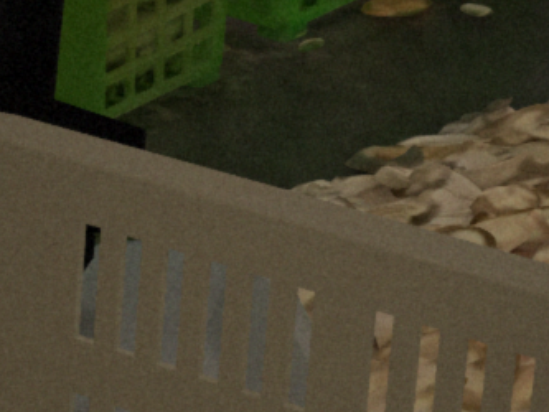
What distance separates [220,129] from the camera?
1.245 m

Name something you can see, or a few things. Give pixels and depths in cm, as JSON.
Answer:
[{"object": "heap slice", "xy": [416, 187], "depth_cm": 115.1}]

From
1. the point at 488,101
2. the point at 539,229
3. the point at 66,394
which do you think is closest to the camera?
the point at 66,394

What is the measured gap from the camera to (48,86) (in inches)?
37.93

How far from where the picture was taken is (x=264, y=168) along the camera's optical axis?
121.2 cm

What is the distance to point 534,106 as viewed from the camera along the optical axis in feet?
3.965

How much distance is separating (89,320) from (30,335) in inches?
12.24

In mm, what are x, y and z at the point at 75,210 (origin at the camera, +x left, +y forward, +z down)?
(46, 759, 1)

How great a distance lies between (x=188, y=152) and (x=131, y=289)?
146 mm

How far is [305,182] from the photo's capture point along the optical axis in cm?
120.1

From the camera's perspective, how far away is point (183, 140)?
1.236 m

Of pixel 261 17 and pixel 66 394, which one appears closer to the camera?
pixel 66 394

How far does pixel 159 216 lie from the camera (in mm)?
745

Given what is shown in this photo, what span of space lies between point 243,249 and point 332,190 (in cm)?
44.5

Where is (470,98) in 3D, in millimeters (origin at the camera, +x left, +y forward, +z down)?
(-75, 1270, -41)

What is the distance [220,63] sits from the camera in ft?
4.197

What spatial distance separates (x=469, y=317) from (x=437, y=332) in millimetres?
344
